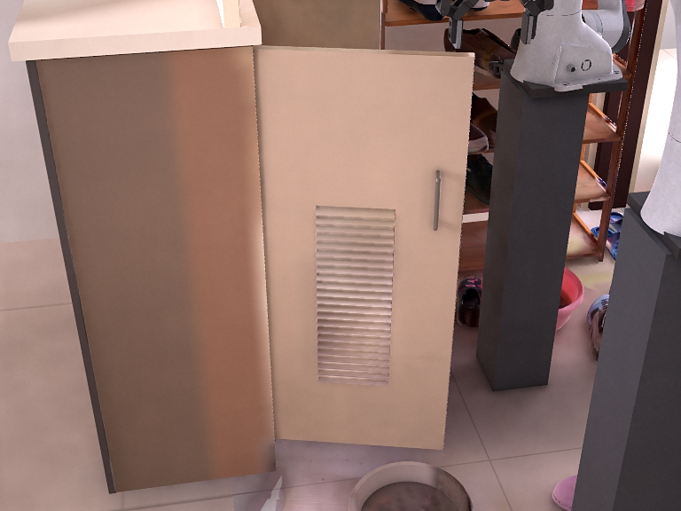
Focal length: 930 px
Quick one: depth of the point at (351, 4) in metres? It's roughly 2.17 metres from the lens.
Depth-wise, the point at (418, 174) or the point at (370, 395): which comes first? Should be the point at (418, 174).
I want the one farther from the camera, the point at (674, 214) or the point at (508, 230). The point at (508, 230) is the farther one.
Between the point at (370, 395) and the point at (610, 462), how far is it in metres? Around 0.51 metres.
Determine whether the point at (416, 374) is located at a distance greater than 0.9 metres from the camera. Yep.
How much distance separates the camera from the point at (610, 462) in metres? Its depth is about 1.62 metres.
